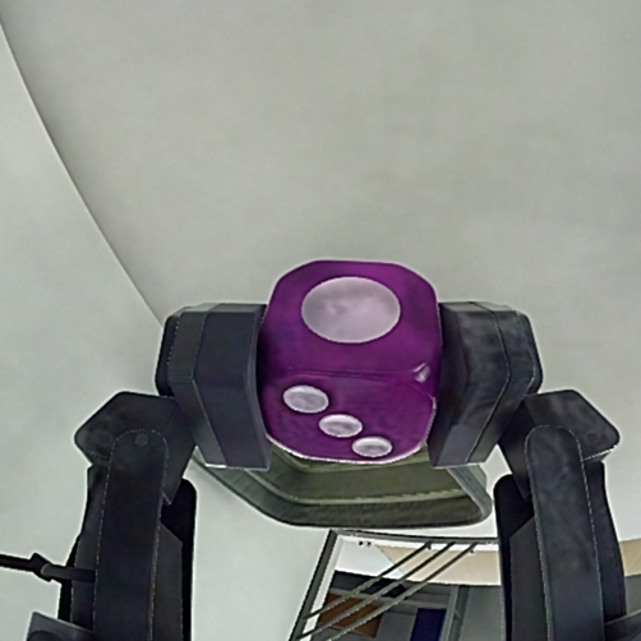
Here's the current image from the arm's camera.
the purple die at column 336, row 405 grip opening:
35 millimetres.
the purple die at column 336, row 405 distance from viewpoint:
77 millimetres.
